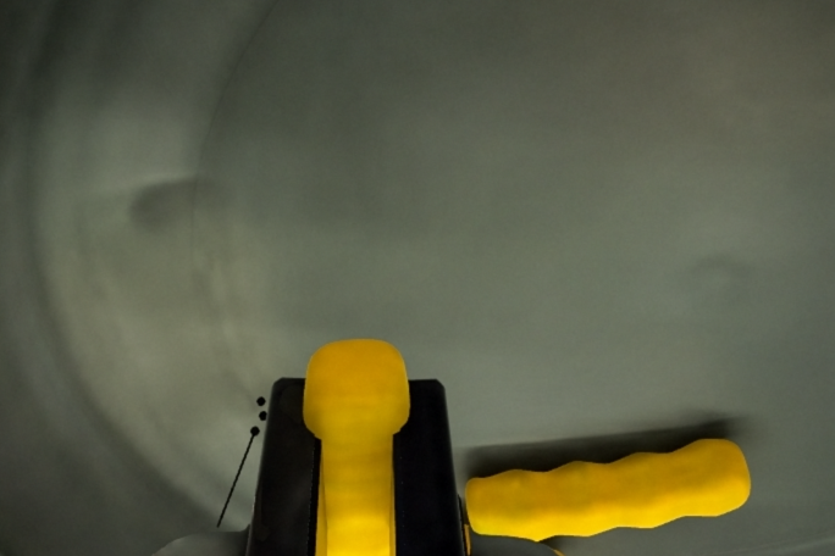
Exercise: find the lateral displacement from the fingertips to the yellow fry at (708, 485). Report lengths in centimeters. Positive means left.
-6.4
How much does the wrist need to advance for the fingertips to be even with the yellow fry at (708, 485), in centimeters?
3.1
